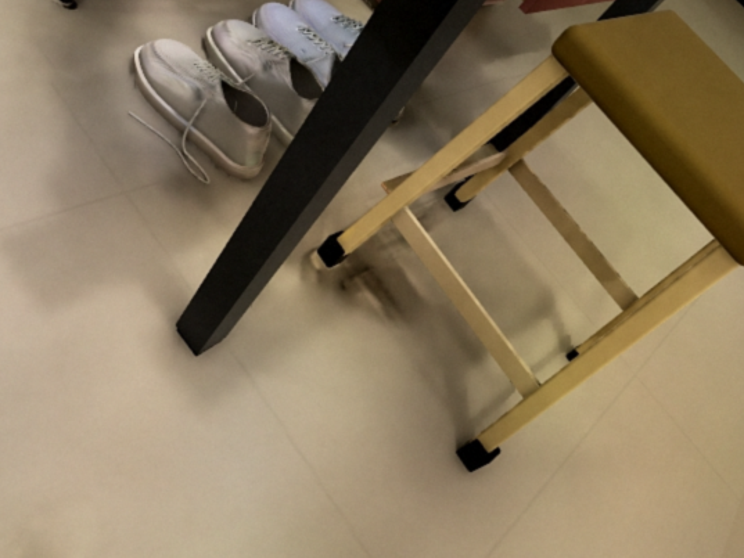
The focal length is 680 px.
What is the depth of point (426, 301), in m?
0.97
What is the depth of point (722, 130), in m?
0.65
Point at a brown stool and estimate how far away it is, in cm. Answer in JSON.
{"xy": [714, 166], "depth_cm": 59.1}
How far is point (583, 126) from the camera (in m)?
1.52
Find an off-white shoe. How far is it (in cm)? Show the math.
Position in the image: (191, 87)
Edges: (133, 68), (263, 163)
Apparent size = √((263 - 133)² + (163 - 68)²) = 161 px
Actual size ≈ 22.3 cm
Distance from the camera = focal length · actual size / apparent size = 680 · 22.3 / 161 = 94.2 cm
